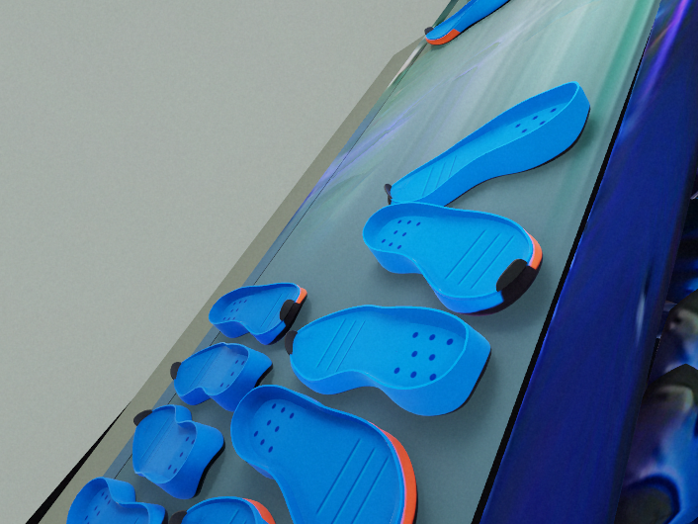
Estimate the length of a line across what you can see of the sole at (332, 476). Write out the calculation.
Physical span: about 9.2 cm
Edges: (288, 510), (390, 434)
Apparent span = sqrt((390 - 288)^2 + (510 - 434)^2) = 127 px
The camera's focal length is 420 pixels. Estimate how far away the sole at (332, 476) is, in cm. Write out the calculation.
Distance from the camera = focal length * physical span / apparent span = 420 * 9.2 / 127 = 30.4 cm
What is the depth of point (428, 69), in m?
0.877
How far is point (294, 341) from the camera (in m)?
0.446
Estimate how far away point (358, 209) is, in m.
0.644
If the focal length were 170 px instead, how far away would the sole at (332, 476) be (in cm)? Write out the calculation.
Distance from the camera = focal length * physical span / apparent span = 170 * 9.2 / 127 = 12.3 cm
